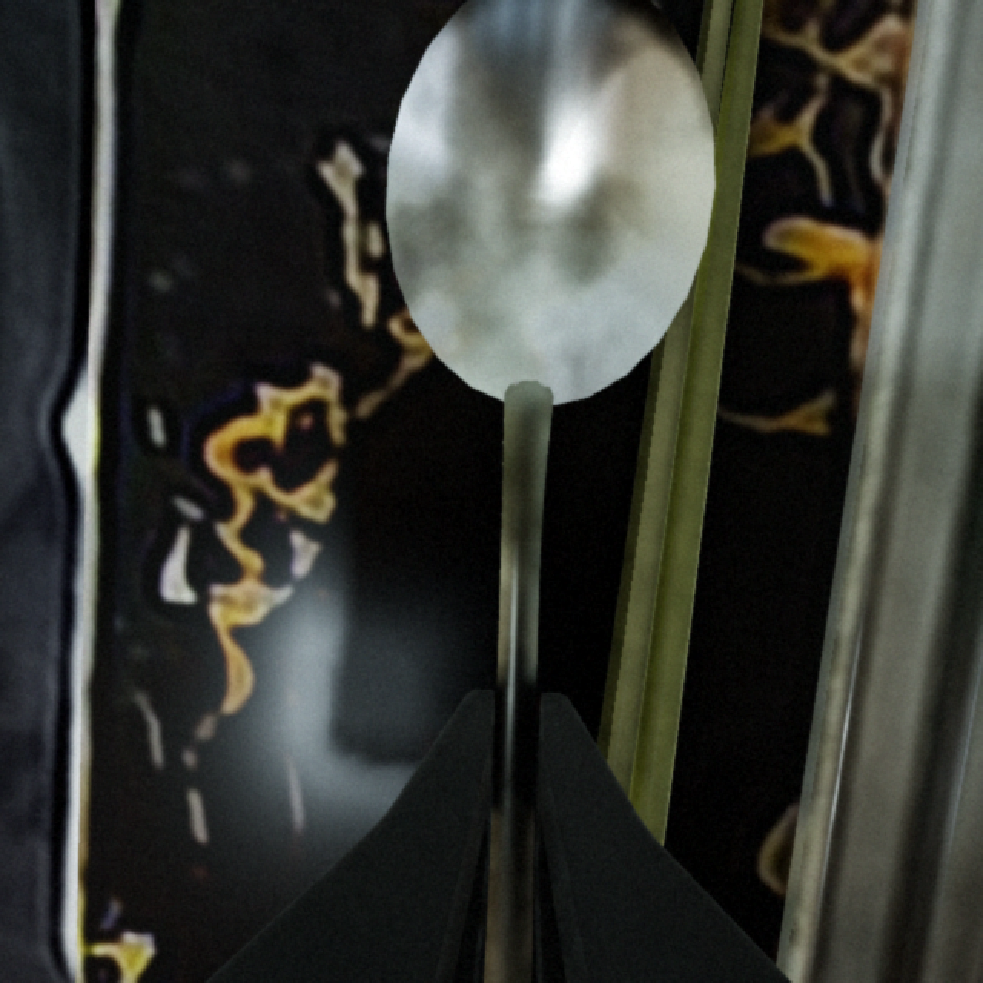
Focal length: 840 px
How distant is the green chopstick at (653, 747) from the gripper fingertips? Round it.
Approx. 0.04 m.
